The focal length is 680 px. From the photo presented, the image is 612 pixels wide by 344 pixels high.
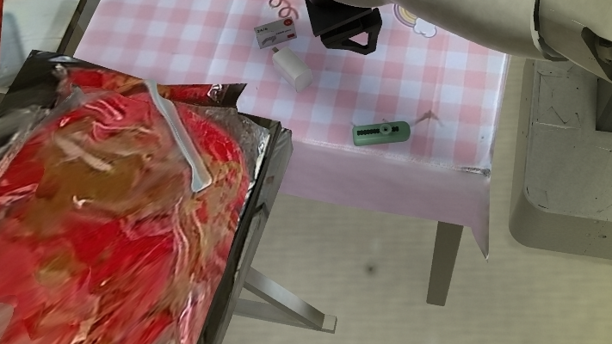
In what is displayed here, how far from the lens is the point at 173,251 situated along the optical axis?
2.391 ft

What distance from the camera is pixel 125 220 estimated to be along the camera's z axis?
0.759 metres

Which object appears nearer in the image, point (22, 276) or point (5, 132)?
point (22, 276)

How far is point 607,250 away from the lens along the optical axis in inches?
53.06

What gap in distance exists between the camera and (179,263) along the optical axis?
2.379 feet

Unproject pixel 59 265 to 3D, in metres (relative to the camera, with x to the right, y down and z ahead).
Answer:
(-0.269, 0.102, 0.741)

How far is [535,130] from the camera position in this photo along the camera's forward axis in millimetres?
1331

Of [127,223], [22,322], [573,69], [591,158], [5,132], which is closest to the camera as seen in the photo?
[22,322]

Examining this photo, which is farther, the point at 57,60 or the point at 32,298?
the point at 57,60

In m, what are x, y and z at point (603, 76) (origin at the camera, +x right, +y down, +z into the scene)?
(0.172, -0.055, 0.391)

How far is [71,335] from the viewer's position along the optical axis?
69.8cm

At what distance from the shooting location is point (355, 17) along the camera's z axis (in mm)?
696

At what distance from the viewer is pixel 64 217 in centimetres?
76.4

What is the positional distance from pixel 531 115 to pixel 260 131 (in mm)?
744

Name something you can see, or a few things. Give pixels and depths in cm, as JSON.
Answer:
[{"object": "small white product box", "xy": [268, 37], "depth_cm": 89.8}]

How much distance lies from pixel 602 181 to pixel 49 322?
100.1cm

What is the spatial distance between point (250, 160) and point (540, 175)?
716mm

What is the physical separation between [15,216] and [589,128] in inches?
41.31
